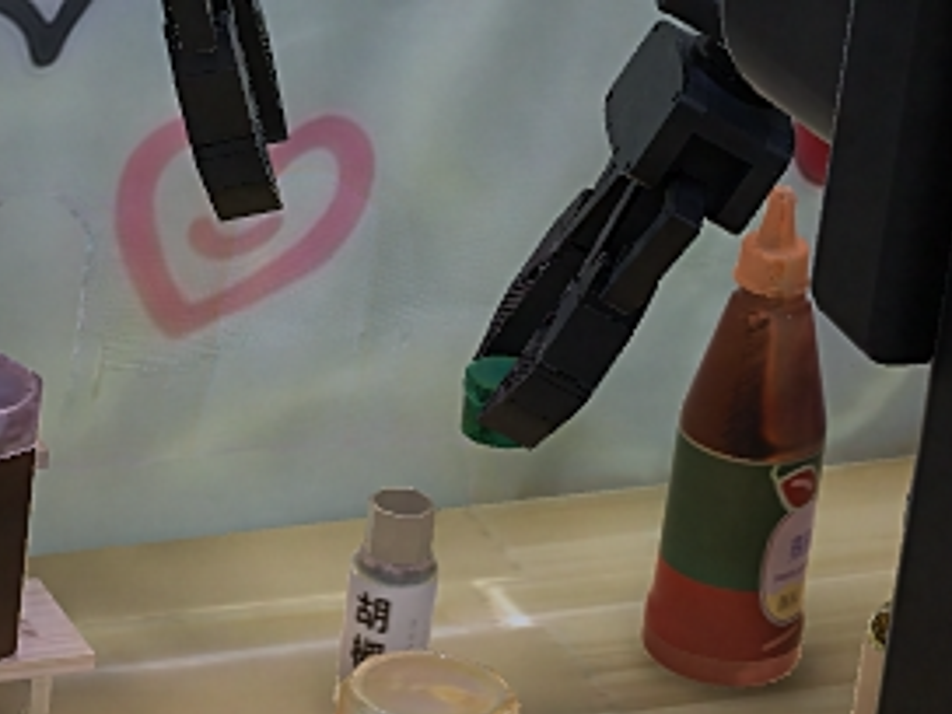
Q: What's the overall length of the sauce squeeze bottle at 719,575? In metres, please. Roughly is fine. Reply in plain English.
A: I'd say 0.2 m.
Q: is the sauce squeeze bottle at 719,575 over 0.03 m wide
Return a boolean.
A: True
